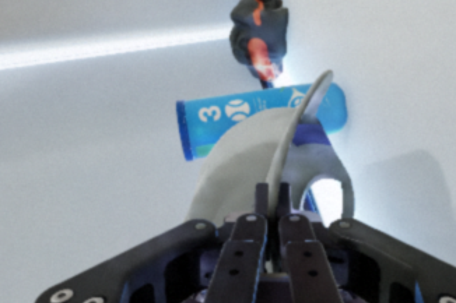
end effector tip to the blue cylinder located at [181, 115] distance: 25.5 centimetres
